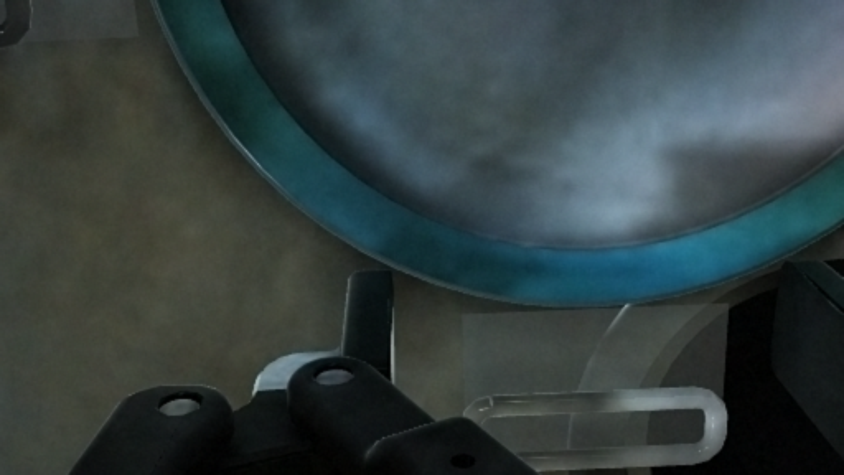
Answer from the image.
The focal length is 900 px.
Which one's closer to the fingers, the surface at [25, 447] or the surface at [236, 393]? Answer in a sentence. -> The closer one is the surface at [236, 393].
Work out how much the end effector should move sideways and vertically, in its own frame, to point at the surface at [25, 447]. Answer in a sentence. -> Move 11.2 cm to the left and 3.8 cm down.
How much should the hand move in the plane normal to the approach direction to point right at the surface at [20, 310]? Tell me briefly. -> 10.8 cm to the left and 0.7 cm down.
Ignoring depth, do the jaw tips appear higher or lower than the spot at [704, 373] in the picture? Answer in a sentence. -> In the picture, the jaw tips appear higher than the spot at [704, 373].
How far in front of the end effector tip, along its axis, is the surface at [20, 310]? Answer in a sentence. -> That'd be 1.2 cm.
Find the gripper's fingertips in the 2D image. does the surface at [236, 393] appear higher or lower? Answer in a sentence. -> The surface at [236, 393] is lower in the 2D image.
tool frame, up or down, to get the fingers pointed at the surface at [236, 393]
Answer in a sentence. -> Shift down.
